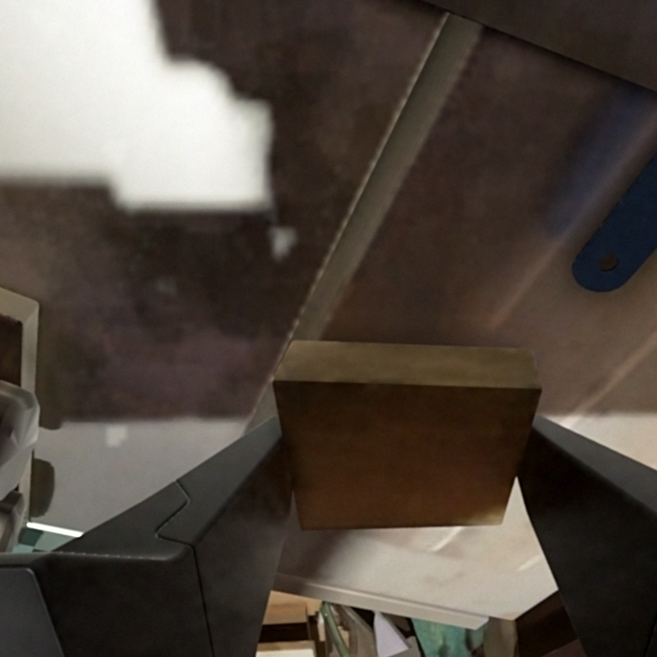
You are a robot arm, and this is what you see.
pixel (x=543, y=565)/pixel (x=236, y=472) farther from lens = pixel (x=543, y=565)
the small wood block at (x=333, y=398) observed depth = 3 inches
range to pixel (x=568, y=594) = 3 inches
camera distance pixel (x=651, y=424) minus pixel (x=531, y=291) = 1 inch
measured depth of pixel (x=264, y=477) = 3 inches
